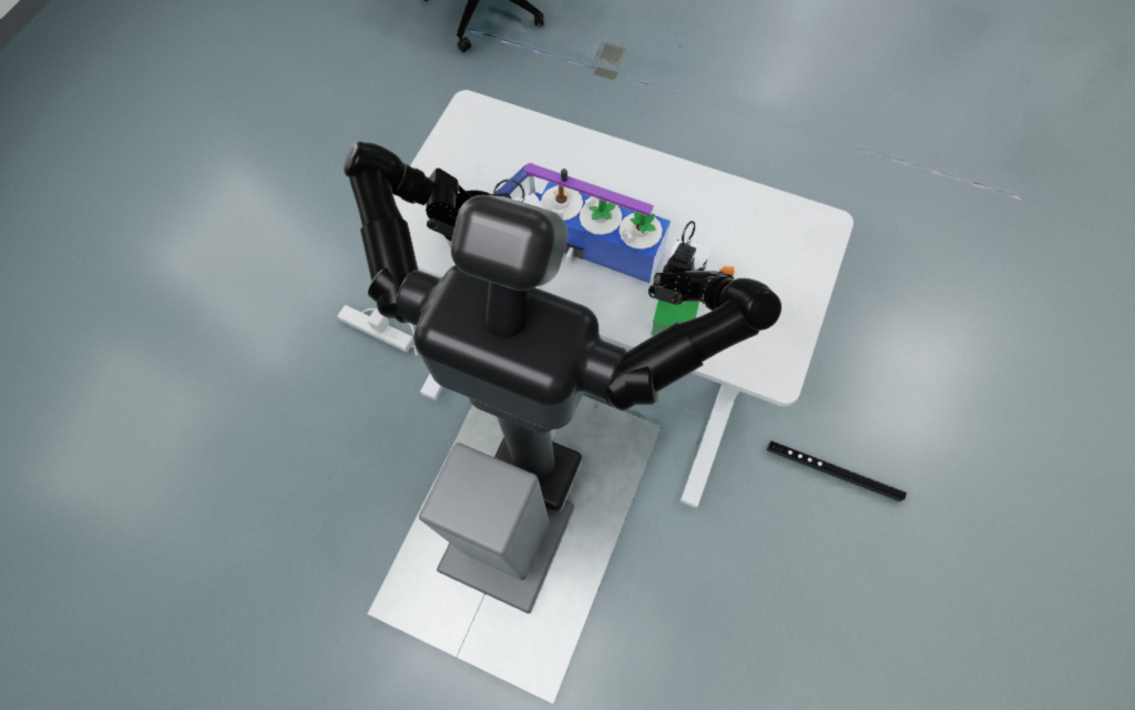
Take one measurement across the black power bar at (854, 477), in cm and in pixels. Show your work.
Real size: about 46.3 cm
Edge pixels: (768, 445), (905, 497)
Size in the image = sqrt((905 - 768)^2 + (497 - 445)^2) = 147 px
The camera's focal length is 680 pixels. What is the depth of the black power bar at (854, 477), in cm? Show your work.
Distance = focal length * real size / size in the image = 680 * 46.3 / 147 = 214.2 cm
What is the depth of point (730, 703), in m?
2.051
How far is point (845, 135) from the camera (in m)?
2.870
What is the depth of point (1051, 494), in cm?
227.4
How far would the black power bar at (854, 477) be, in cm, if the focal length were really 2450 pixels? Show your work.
Distance = focal length * real size / size in the image = 2450 * 46.3 / 147 = 771.7 cm
